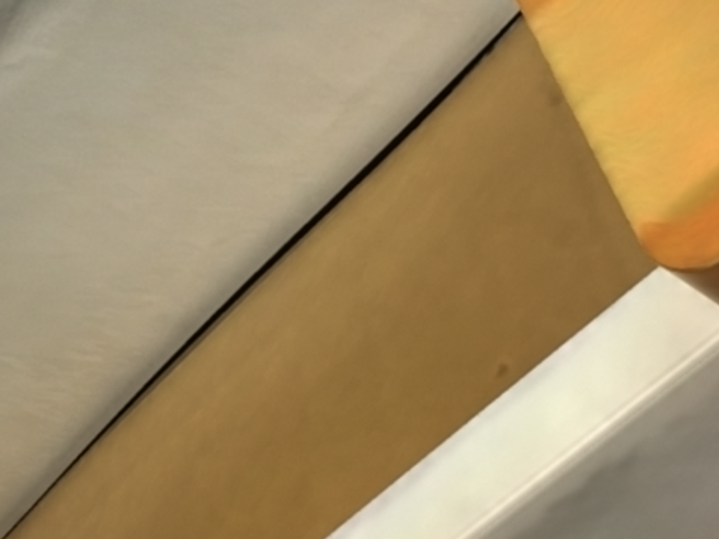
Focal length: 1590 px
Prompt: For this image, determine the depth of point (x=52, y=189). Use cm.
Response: 32.2 cm.

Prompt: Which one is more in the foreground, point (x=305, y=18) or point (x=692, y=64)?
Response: Point (x=692, y=64).

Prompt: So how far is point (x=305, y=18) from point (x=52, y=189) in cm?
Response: 6.3 cm.

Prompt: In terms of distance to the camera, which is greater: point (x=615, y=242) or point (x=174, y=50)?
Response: Point (x=174, y=50).

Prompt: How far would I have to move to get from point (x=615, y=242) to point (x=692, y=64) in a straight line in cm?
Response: 12.1 cm.

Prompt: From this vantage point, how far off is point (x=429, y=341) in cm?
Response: 28.2 cm.

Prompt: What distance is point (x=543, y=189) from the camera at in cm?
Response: 27.9 cm.

